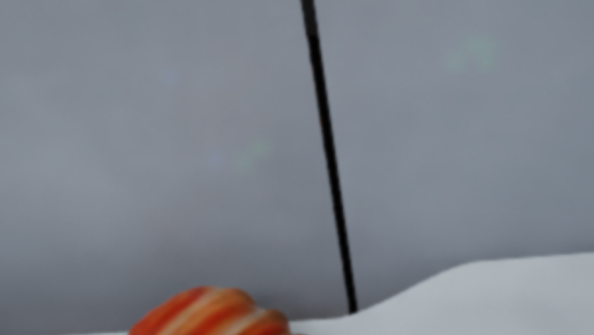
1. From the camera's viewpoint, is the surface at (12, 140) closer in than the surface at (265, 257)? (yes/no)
Yes.
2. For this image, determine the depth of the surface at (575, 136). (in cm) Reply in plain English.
About 27 cm from the camera.
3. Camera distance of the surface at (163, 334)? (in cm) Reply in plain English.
Approximately 26 cm.
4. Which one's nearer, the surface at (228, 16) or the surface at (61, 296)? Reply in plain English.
The surface at (228, 16) is closest.
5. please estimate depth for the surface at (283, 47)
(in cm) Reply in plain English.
Maybe 25 cm.
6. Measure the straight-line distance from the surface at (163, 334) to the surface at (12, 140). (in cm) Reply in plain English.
Roughly 10 cm in a straight line.
